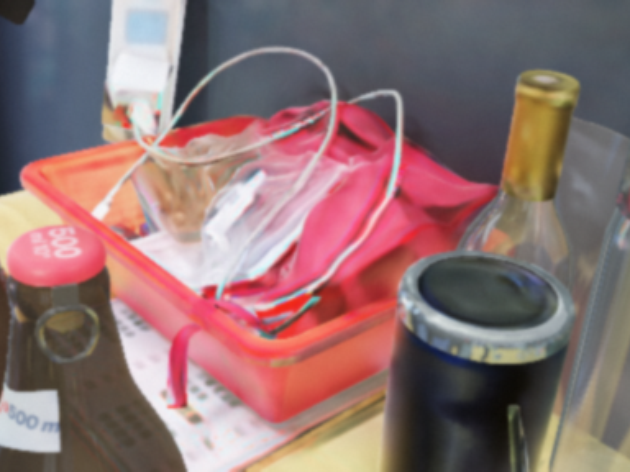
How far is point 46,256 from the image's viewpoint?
24.4 cm

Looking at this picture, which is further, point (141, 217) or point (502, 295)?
point (141, 217)

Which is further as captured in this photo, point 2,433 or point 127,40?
point 127,40

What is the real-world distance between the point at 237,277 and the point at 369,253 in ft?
0.333

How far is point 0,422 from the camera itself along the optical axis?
267 millimetres

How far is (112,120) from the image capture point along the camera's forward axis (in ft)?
2.222

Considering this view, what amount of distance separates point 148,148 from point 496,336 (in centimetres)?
35.0

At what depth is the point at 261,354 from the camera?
45.5 centimetres

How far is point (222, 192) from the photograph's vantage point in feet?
1.939

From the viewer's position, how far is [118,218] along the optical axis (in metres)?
0.690

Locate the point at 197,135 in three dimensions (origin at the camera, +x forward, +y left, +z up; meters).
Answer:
(0.729, 0.097, 0.084)

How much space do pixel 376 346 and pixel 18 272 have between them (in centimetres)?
33.4

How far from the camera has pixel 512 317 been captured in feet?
1.173

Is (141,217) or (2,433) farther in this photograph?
(141,217)

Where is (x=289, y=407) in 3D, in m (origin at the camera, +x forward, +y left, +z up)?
(0.523, 0.015, -0.103)

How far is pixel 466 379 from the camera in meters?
0.352

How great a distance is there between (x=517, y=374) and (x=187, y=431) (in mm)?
245
